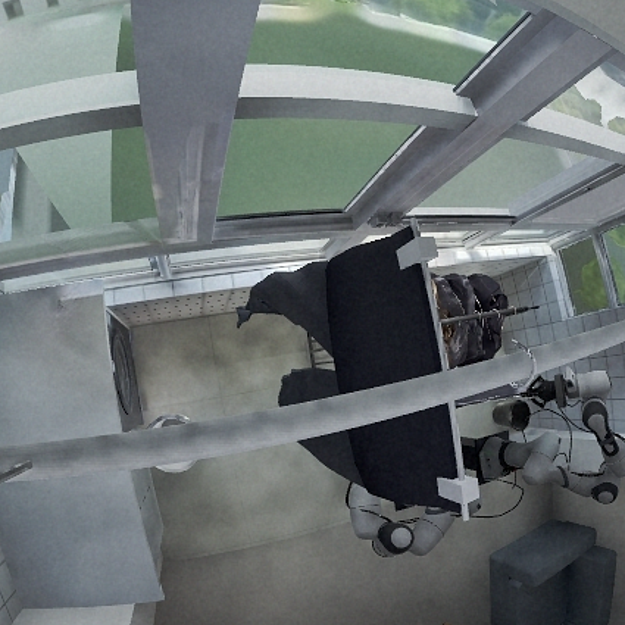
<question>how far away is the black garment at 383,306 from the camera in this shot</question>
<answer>52cm</answer>
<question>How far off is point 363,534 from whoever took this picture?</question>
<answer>118cm</answer>
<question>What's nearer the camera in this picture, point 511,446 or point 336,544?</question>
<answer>point 511,446</answer>
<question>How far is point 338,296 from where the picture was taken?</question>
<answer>65cm</answer>
